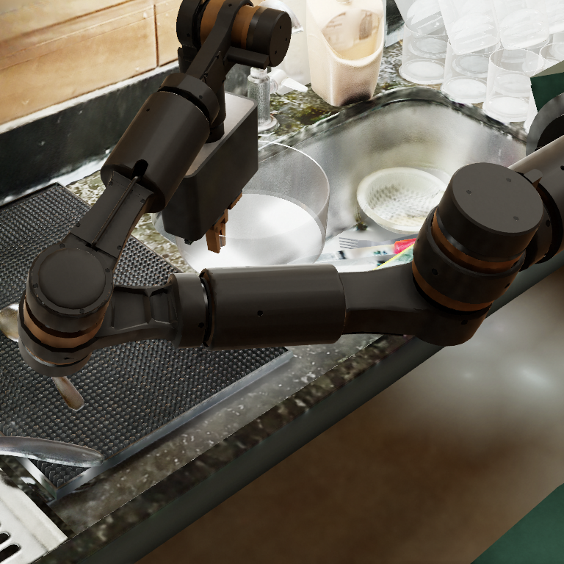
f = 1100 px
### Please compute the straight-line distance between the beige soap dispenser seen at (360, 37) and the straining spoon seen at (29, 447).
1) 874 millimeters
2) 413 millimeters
1

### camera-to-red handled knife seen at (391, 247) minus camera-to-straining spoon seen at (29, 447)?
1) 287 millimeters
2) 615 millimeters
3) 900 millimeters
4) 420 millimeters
2

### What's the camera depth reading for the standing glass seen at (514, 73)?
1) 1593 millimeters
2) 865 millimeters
1

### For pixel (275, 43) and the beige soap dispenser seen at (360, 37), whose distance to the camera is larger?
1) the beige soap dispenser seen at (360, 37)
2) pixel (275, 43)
1

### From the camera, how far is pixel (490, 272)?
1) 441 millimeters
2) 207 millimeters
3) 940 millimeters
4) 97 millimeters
3

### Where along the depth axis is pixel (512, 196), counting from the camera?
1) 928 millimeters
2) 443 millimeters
1

